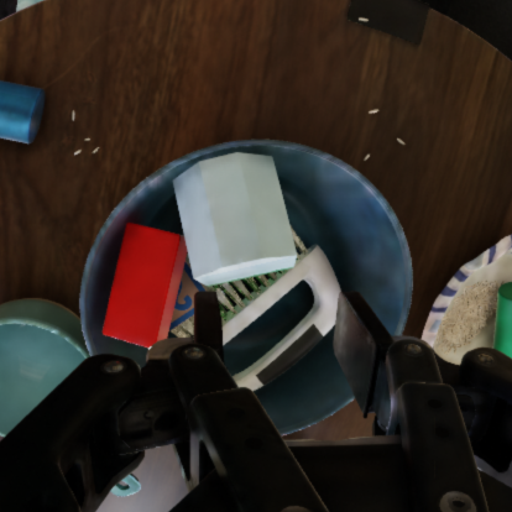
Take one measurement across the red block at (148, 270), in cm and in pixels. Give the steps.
Actual span ~ 5.8 cm
Edge pixels: (132, 342), (159, 228)
Span in the image = sqrt((159 - 132)**2 + (342 - 228)**2) = 117 px
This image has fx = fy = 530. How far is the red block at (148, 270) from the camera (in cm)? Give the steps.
Depth = focal length * actual span / span in the image = 530 * 5.8 / 117 = 26.3 cm
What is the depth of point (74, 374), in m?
0.114
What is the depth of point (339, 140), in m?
0.298
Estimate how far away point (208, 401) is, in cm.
9.7
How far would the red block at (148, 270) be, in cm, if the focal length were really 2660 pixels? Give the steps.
Depth = focal length * actual span / span in the image = 2660 * 5.8 / 117 = 131.9 cm
